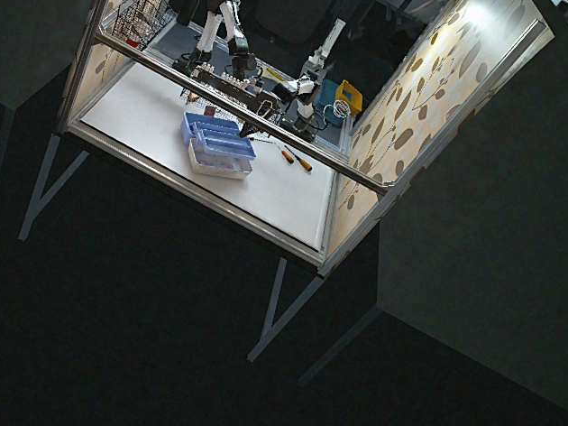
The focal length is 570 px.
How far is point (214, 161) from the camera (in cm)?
241.8
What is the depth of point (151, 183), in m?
2.266
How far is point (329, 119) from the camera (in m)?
3.105
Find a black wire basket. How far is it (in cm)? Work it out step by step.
Position in the image: (148, 41)
Opposite edges: (125, 0), (156, 37)
Size in pixels = √((156 - 125)² + (37 - 0)²) = 48 px
True size ≈ 18.4 cm
Distance from the camera = focal length · true size / size in pixels = 570 · 18.4 / 48 = 218.5 cm
